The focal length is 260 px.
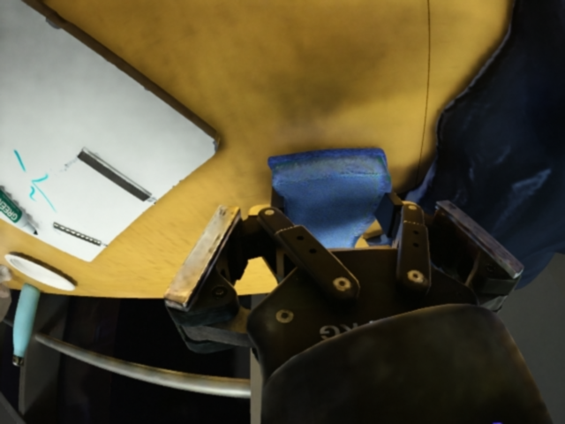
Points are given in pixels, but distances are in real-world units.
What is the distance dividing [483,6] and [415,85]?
2.27 inches

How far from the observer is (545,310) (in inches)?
10.11

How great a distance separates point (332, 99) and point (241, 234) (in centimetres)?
7.9

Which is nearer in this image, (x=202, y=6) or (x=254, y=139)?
(x=202, y=6)

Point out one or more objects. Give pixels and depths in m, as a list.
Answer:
- white plate [36, 269]: 0.367 m
- light blue bottle [19, 333]: 0.415 m
- green marker [18, 218]: 0.168 m

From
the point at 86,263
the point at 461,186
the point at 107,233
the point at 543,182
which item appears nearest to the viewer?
the point at 543,182

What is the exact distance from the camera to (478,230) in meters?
0.097

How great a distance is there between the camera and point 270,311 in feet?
0.249

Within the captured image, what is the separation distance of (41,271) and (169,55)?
0.569m

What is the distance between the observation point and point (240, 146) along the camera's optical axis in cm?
14.5

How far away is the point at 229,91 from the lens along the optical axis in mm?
115

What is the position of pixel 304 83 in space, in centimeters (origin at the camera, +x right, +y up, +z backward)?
(1.0, 6.1, -11.2)

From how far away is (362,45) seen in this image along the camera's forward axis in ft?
0.310

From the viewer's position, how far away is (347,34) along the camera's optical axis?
9.1 centimetres

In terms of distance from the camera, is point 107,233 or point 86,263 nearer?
point 107,233

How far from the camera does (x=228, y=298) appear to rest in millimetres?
78

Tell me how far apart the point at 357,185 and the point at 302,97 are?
0.055 m

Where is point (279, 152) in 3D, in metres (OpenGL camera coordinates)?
(-0.002, 0.035, -0.150)
